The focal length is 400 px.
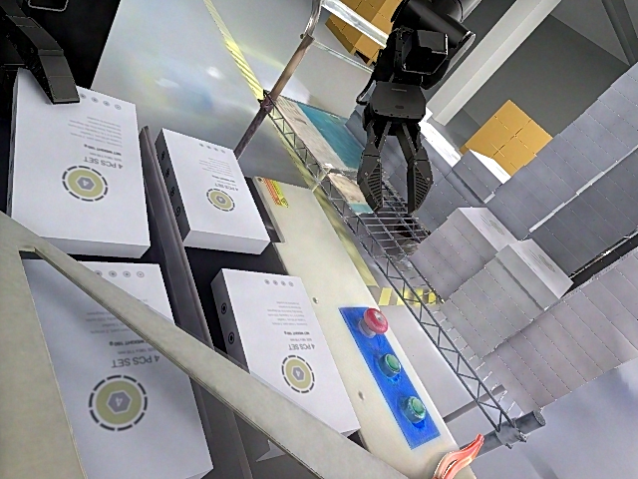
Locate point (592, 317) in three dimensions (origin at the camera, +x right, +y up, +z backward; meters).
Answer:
(0.421, -0.120, -0.609)

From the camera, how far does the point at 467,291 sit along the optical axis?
712 millimetres

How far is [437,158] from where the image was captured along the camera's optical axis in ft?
3.250

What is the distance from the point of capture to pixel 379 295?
6.876 feet

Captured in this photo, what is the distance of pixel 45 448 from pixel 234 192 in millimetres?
383

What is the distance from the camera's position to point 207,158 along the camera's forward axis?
57.0cm

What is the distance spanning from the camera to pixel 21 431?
0.708 ft

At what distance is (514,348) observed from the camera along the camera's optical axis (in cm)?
67.8

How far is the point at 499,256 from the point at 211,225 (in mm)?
480

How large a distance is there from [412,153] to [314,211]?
0.217 metres

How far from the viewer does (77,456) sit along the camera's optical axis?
22.2 centimetres

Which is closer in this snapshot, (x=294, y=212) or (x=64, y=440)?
(x=64, y=440)

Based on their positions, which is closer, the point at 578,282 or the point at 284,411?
the point at 284,411

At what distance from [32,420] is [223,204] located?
334 millimetres

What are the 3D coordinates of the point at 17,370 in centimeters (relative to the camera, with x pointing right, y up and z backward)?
(-17.8, -7.7, -23.4)

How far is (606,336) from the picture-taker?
0.599m

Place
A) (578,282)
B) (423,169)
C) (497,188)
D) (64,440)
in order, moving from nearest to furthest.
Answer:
(64,440) < (423,169) < (578,282) < (497,188)
